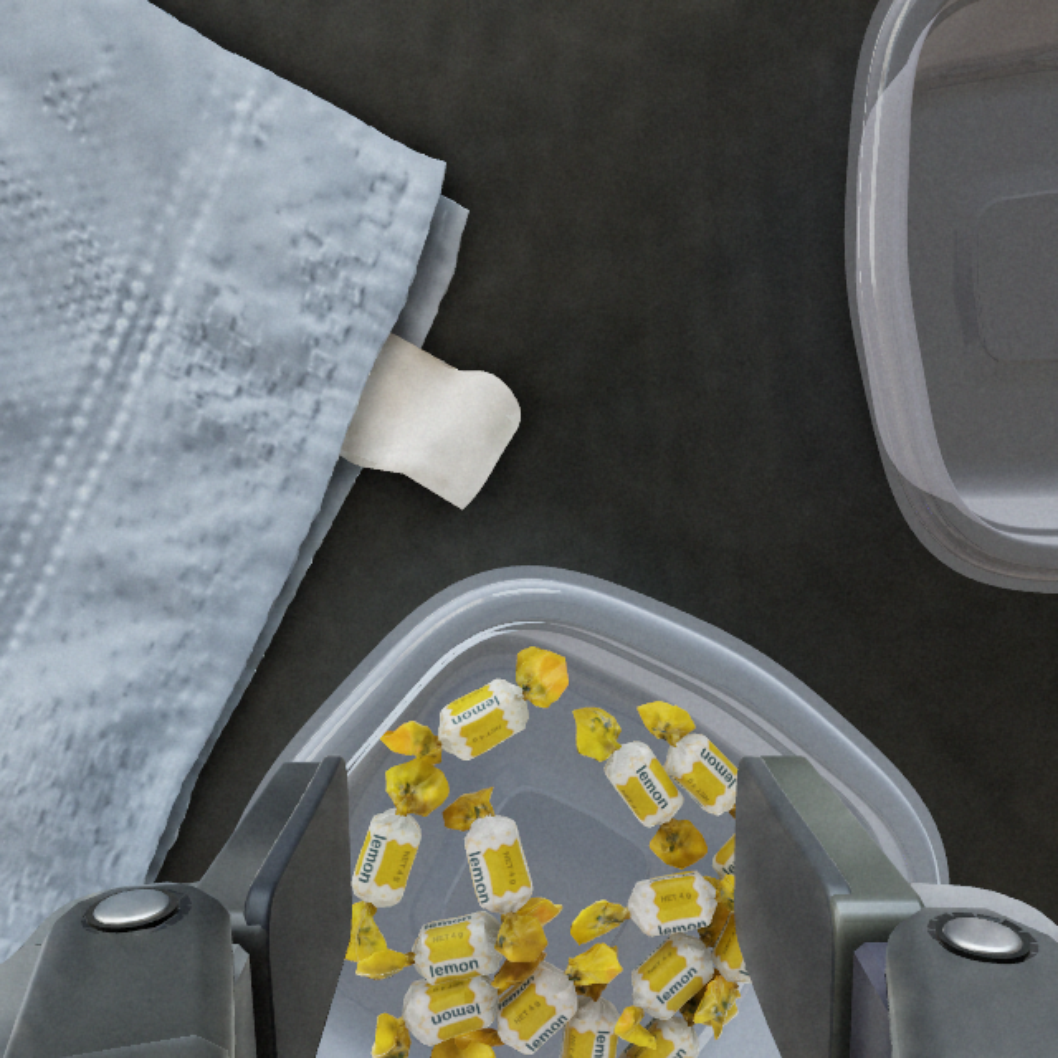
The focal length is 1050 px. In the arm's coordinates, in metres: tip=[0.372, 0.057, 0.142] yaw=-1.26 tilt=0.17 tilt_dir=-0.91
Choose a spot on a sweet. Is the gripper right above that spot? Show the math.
Sweet: at (633, 771)
Where the gripper would land: (447, 647)
Error right in the image ≈ 0.056 m
Error up in the image ≈ -0.043 m
Image right, in the arm's axes = (cos(yaw), sin(yaw)) = (cos(-1.26), sin(-1.26)) = (0.306, -0.952)
Image up, in the arm's axes = (-sin(yaw), cos(yaw)) = (0.952, 0.306)
Move = error right × image right + error up × image up = 0.056 × (0.306, -0.952) + (-0.043) × (0.952, 0.306) = (-0.024, -0.066) m
Goal = tip + move = (0.372, 0.057) + (-0.024, -0.066) = (0.348, -0.009) m
Distance to move = √((-0.024)² + (-0.066)²) = 0.070 m
Lined up (within 0.02 m)? 0.070 ≥ 0.02, so no
